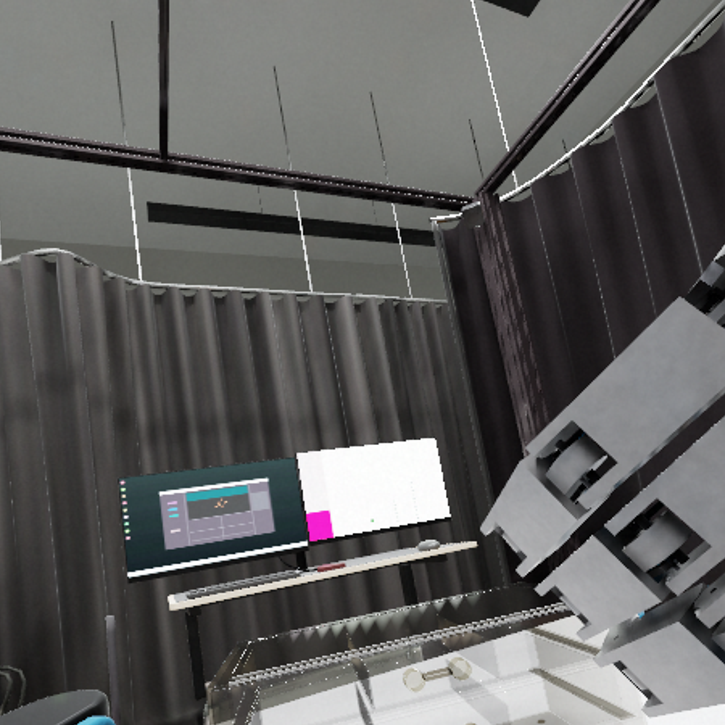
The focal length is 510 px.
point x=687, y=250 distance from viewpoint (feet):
5
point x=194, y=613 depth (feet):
4
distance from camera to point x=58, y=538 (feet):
6
